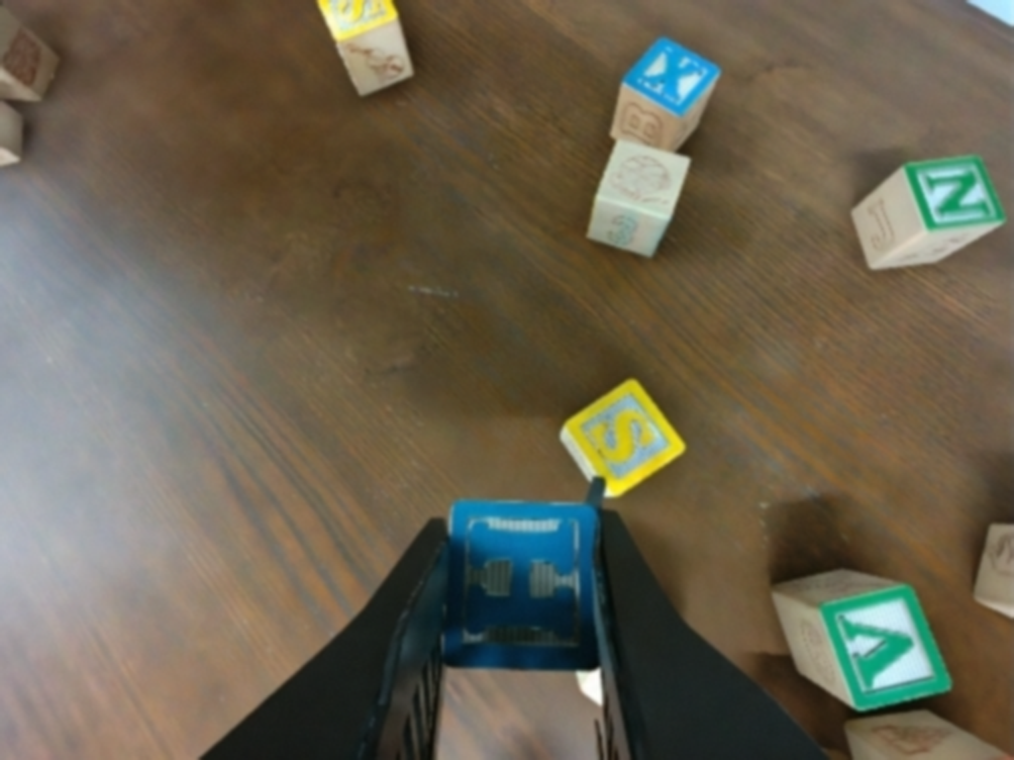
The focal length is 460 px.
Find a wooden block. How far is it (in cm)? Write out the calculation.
Position in the image: (620, 452)
Opposite edges: (580, 467), (661, 411)
Size in the image = √((661 - 580)² + (467 - 411)²) = 98 px
True size ≈ 3.6 cm
Distance = focal length × true size / size in the image = 460 × 3.6 / 98 = 16.9 cm
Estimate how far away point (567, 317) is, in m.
0.20
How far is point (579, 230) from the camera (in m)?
0.21
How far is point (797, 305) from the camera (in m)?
0.20
